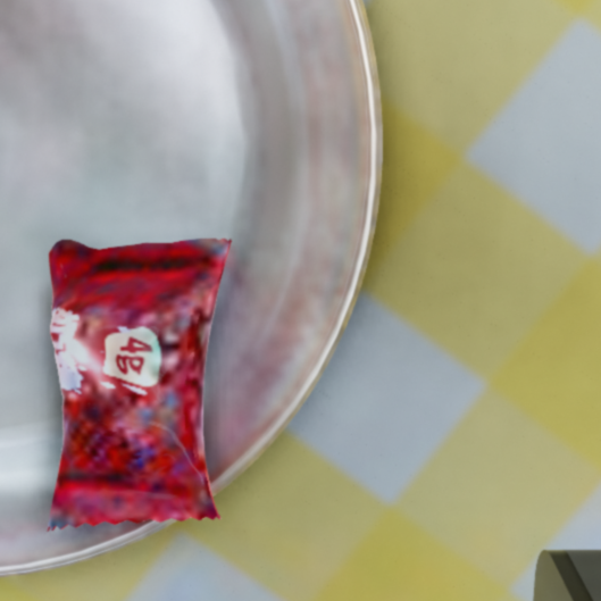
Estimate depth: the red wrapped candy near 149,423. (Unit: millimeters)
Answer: 152 mm
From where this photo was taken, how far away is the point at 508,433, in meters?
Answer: 0.170 m
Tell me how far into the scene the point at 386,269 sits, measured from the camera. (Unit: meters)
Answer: 0.163 m
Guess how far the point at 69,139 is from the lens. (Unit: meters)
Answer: 0.158 m
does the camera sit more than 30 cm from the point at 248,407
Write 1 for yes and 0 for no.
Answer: 0
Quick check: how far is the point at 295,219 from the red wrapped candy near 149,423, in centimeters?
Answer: 3.9 cm
